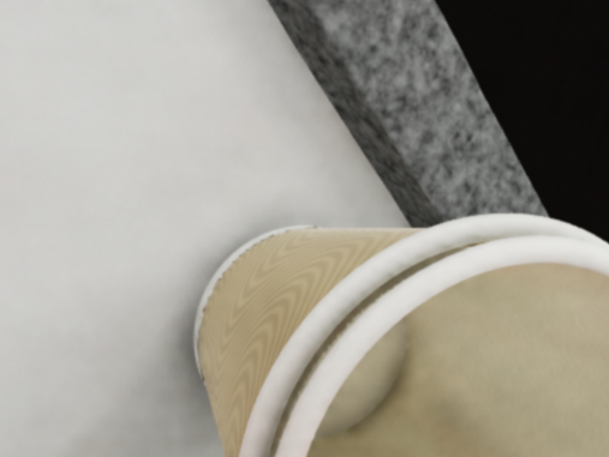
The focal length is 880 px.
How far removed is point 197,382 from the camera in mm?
218

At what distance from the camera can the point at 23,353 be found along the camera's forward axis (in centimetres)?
19.6

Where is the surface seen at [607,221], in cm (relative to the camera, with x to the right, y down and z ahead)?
(45.9, -1.1, 132.4)

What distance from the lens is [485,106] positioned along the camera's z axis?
0.227 metres

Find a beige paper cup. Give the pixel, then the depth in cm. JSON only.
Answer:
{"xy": [284, 282], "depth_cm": 15.9}

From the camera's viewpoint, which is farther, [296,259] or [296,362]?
[296,259]

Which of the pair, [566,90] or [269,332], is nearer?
[269,332]

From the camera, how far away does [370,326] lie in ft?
0.385

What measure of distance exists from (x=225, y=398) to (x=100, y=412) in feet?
0.198

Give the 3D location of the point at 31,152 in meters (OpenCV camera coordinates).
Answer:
(-0.059, -0.016, 0.191)

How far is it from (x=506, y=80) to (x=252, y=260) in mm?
1055

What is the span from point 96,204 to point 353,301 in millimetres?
92

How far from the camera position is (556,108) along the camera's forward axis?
1.240 m

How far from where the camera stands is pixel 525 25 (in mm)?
1191

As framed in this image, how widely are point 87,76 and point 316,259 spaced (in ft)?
0.239

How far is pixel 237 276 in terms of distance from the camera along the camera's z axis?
0.192 m

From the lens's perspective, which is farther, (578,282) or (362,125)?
(362,125)

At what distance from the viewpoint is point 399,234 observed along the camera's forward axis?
150 mm
